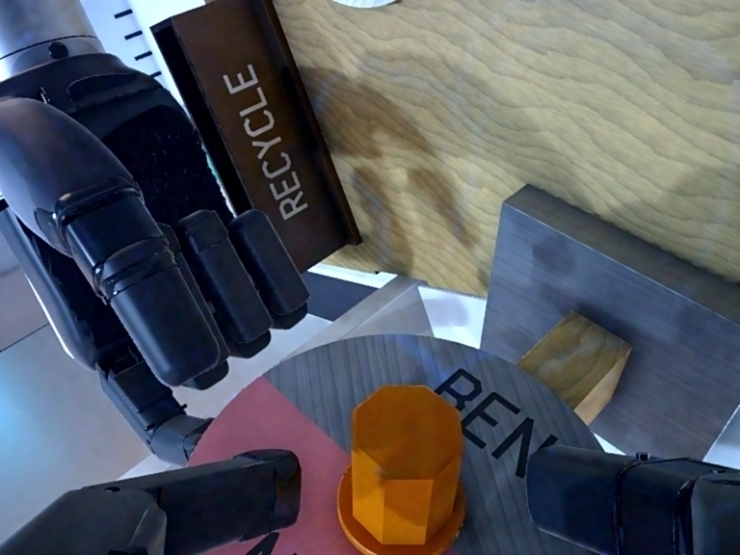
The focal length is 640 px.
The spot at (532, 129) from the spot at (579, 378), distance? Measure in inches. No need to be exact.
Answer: Around 3 inches, point to point.
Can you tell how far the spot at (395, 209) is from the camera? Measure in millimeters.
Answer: Roughly 309 millimeters from the viewpoint.
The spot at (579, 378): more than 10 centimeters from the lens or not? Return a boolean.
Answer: true
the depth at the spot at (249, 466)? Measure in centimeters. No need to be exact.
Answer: It's 13 centimeters away.
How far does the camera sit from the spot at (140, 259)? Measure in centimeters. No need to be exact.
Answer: Somewhere near 17 centimeters.
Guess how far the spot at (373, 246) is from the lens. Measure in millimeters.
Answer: 340 millimeters, roughly.
